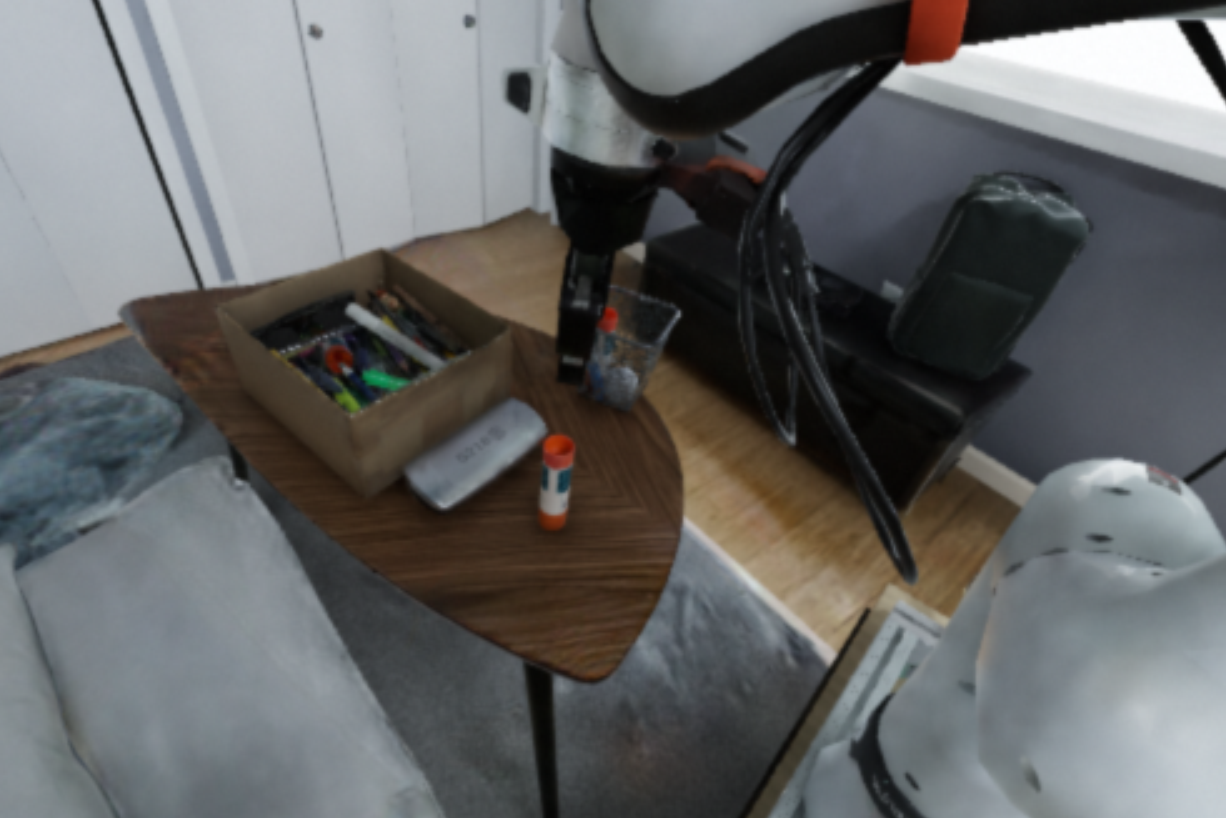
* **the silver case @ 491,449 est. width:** 7 cm
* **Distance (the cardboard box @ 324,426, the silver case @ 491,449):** 16 cm
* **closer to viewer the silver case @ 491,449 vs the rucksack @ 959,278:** the silver case
